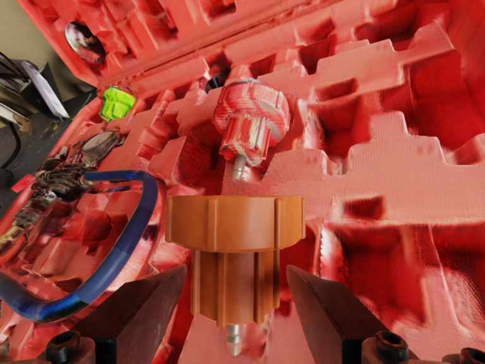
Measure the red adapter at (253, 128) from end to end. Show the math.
Real size ≈ 6.4 cm
Edges: (231, 82), (266, 154)
Apparent size = √((266 − 231)² + (154 − 82)²) = 80 px
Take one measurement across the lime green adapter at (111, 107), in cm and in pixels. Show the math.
Real size ≈ 6.4 cm
Edges: (103, 119), (124, 88)
Apparent size = √((124 − 103)² + (119 − 88)²) = 37 px
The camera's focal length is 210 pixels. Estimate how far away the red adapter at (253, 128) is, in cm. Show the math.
Distance = focal length × real size / apparent size = 210 × 6.4 / 80 = 16.8 cm
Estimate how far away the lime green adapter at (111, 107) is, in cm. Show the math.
Distance = focal length × real size / apparent size = 210 × 6.4 / 37 = 36.3 cm
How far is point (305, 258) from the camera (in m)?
0.150
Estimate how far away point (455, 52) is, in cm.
14.7
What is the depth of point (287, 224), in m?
0.078
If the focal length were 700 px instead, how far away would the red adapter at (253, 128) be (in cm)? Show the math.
Distance = focal length × real size / apparent size = 700 × 6.4 / 80 = 56.0 cm
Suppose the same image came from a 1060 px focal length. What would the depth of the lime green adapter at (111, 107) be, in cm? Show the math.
Distance = focal length × real size / apparent size = 1060 × 6.4 / 37 = 183.4 cm
